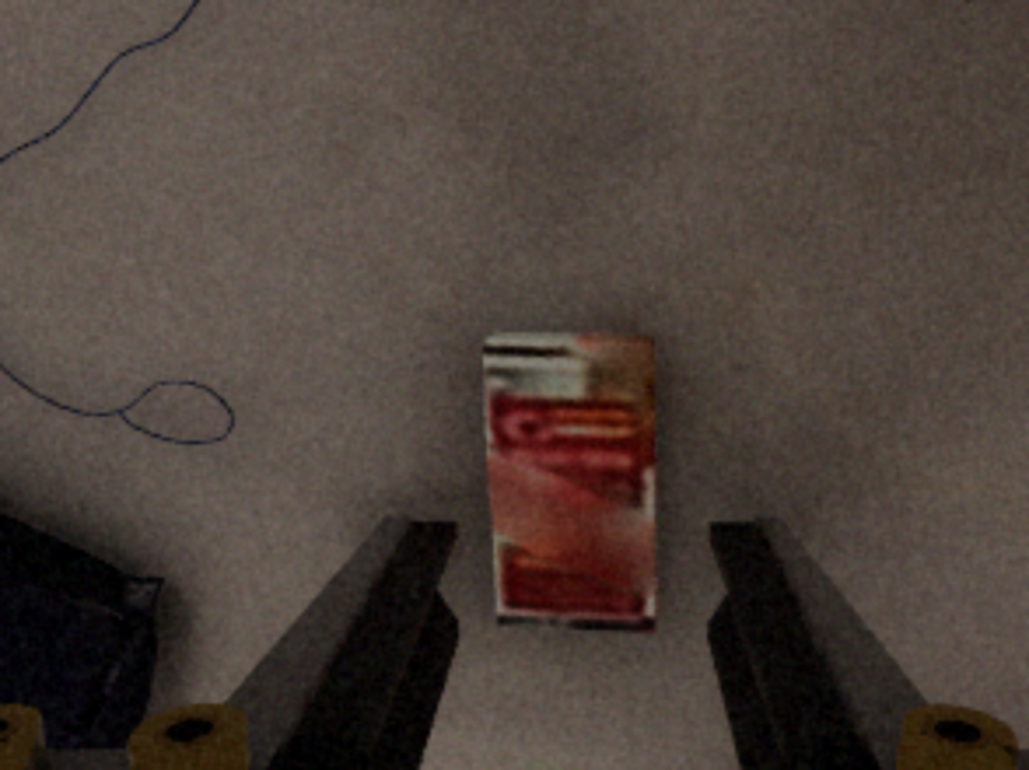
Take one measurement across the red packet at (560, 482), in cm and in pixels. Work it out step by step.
True size ≈ 2.8 cm
Edges: (490, 484), (653, 481)
Apparent size = √((653 - 490)² + (484 - 481)²) = 163 px
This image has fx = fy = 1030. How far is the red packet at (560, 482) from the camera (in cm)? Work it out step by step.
Depth = focal length · true size / apparent size = 1030 · 2.8 / 163 = 17.7 cm
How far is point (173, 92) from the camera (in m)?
0.148
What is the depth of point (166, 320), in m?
0.166
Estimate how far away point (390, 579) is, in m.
0.143
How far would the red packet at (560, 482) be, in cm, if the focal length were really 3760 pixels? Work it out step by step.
Depth = focal length · true size / apparent size = 3760 · 2.8 / 163 = 64.6 cm
